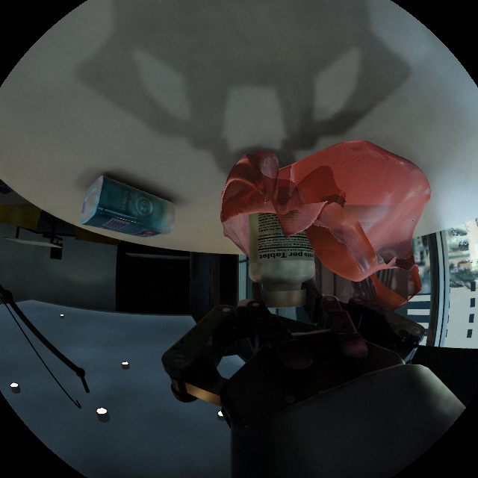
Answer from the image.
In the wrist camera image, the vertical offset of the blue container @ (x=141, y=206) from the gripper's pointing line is 2.9 in up.
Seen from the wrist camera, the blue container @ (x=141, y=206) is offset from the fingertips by 5.0 in left.
